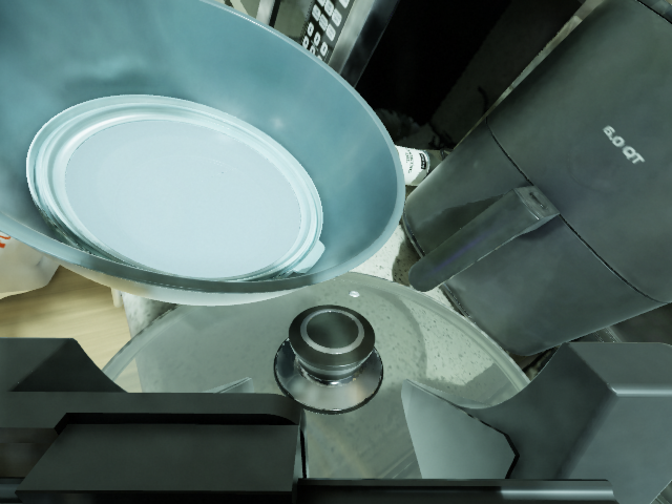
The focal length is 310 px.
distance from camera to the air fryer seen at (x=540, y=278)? Judging by eye, the air fryer seen at (x=540, y=278) is 0.302m from the camera.
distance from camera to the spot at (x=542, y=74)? Judging by eye, the spot at (x=542, y=74) is 0.289m from the camera.
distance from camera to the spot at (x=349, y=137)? Judging by eye, the spot at (x=349, y=137) is 0.321m from the camera.
